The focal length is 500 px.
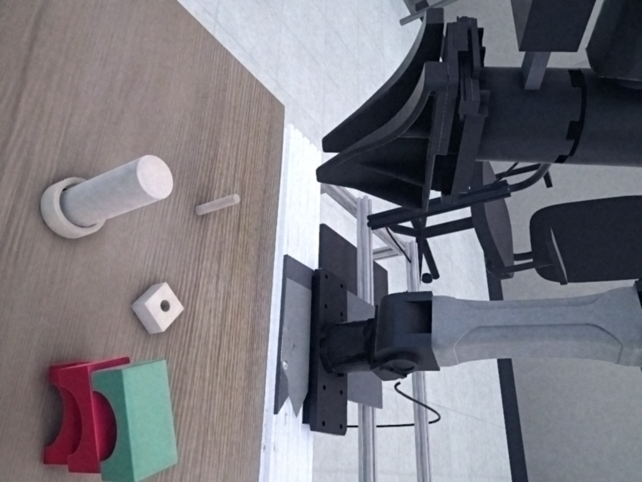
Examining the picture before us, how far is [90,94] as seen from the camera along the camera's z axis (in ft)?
1.324

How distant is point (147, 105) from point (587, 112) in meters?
0.358

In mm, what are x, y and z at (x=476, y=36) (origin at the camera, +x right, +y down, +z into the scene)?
(86, -113, 275)

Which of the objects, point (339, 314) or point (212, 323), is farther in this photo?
point (339, 314)

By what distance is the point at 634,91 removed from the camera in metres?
0.274

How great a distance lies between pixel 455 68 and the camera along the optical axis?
259mm

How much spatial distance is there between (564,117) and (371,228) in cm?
57.8

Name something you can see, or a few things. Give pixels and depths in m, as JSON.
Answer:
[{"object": "thick wooden cylinder", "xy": [108, 200], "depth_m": 0.325}, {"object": "green arch block", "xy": [149, 415], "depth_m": 0.283}, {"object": "thin wooden stick", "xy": [217, 203], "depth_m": 0.463}, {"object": "wooden ring", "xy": [47, 199], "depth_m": 0.343}, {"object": "cube", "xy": [157, 305], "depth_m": 0.394}]

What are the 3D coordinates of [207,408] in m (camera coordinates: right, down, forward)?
(-0.100, 0.147, 0.440)

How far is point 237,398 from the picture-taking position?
47.5 cm

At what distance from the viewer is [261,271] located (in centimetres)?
54.7

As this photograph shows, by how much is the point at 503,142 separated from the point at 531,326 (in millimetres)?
264

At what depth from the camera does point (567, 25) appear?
21.5cm

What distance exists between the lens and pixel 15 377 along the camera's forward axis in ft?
1.021

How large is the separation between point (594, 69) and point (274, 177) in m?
0.401

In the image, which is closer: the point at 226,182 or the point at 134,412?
the point at 134,412

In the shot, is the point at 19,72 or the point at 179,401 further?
the point at 179,401

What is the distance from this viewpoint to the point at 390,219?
0.822 meters
